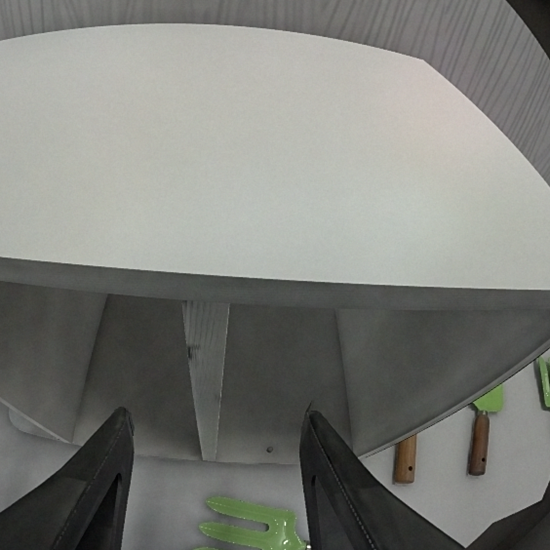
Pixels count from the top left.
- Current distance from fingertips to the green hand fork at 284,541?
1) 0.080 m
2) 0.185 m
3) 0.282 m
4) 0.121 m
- 3) 0.282 m
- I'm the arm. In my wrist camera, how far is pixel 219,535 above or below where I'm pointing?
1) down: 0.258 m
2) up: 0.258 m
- 1) down: 0.258 m
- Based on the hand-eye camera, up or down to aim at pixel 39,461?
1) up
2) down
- 2) down
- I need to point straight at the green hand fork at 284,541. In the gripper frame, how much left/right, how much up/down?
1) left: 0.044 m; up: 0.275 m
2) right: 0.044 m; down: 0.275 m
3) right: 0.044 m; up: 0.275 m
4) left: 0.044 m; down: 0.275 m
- 2) right: 0.044 m; down: 0.275 m
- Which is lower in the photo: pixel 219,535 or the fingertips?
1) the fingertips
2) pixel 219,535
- 2) pixel 219,535
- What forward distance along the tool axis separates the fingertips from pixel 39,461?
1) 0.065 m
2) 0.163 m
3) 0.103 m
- 3) 0.103 m
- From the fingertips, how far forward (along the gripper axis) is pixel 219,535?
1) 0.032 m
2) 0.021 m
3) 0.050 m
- 3) 0.050 m
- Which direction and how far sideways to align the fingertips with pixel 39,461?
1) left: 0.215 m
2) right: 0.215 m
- 1) left: 0.215 m
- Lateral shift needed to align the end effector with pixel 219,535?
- left: 0.017 m
